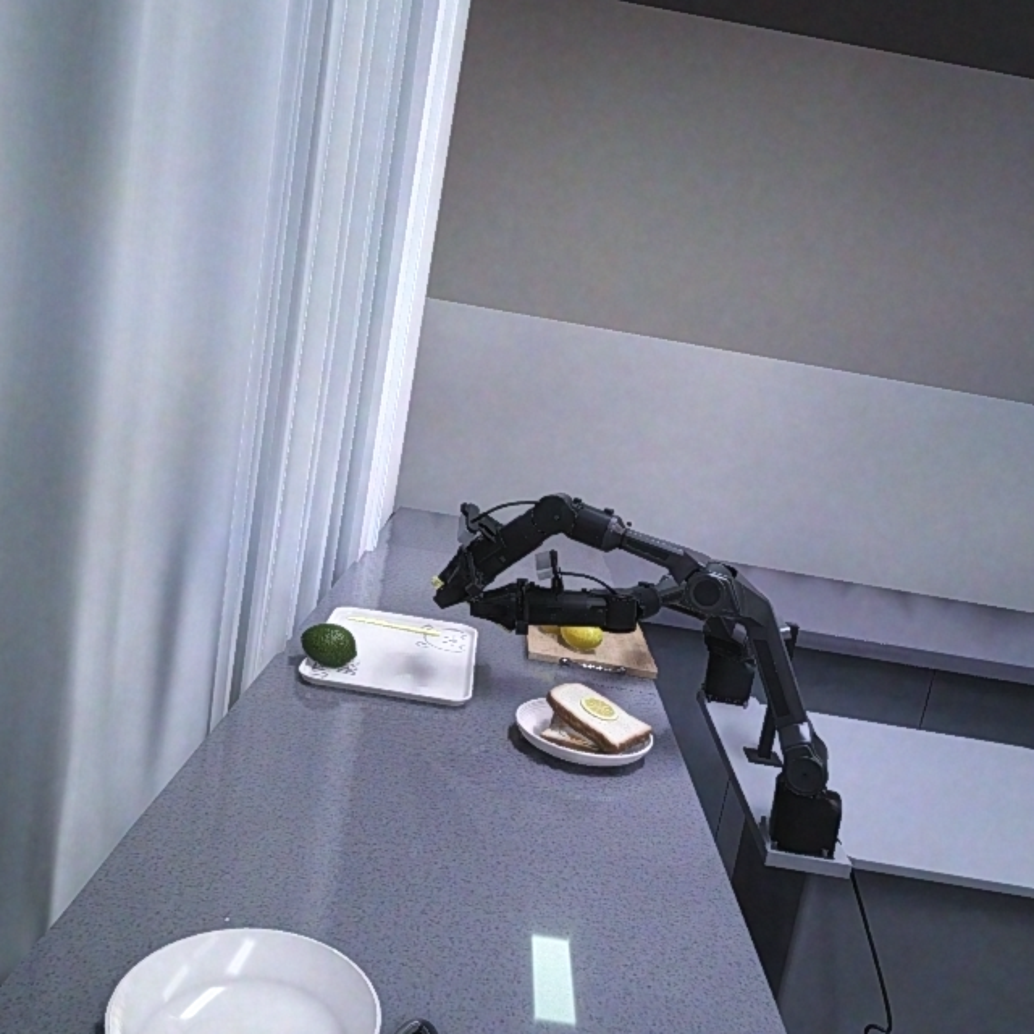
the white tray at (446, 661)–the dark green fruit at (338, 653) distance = 0.21 m
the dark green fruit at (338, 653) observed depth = 1.54 m
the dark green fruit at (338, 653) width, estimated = 0.08 m
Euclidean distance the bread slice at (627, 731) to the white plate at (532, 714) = 0.15 m
